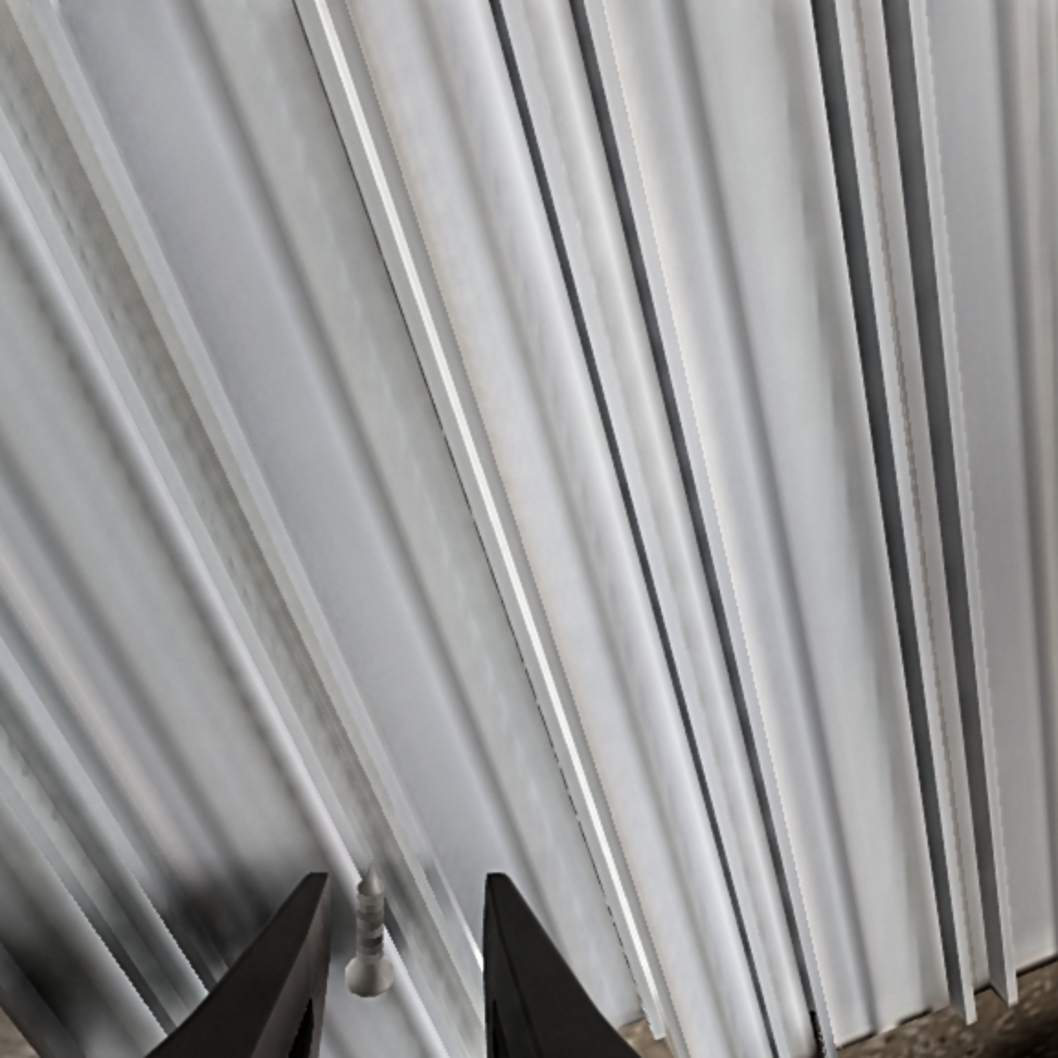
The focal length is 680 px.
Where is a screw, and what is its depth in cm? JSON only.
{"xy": [359, 972], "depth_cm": 10.1}
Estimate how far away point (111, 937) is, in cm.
9.7
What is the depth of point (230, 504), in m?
0.086
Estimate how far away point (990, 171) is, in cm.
8.8
